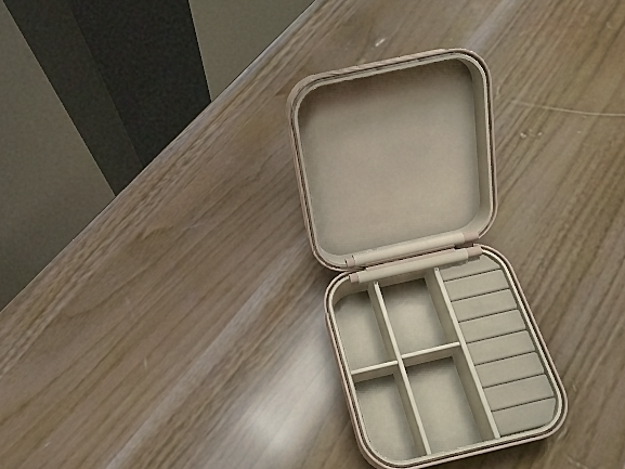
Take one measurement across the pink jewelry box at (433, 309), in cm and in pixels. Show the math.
True size ≈ 19.7 cm
Edges: (375, 61), (468, 455)
Size in pixels = √((468 - 375)² + (455 - 61)²) = 405 px
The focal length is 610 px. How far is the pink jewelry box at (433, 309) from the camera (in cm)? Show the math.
Depth = focal length × true size / size in pixels = 610 × 19.7 / 405 = 29.7 cm
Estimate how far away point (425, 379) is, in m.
0.311
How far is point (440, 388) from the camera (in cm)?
30.9
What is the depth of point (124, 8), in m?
0.616
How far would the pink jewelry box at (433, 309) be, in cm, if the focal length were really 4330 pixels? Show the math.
Depth = focal length × true size / size in pixels = 4330 × 19.7 / 405 = 210.6 cm
